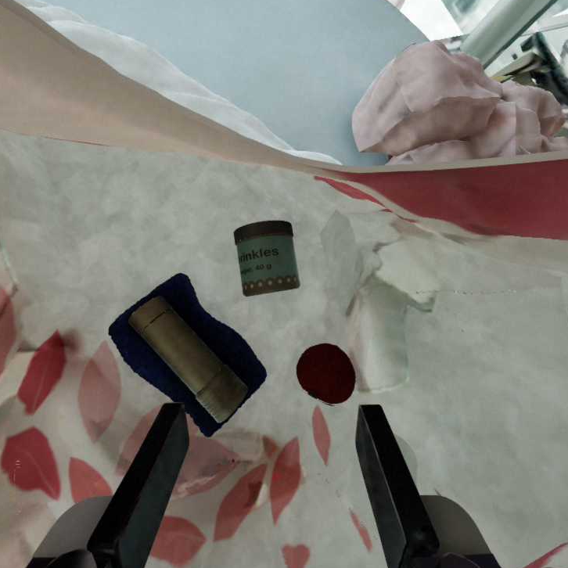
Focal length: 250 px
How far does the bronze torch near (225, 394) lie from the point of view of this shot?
17.5 cm
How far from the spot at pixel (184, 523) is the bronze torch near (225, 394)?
11.0 cm
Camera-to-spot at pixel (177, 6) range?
22.8 cm
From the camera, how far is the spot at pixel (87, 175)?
20.5 cm
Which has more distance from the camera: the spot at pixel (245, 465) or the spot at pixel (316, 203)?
The spot at pixel (245, 465)
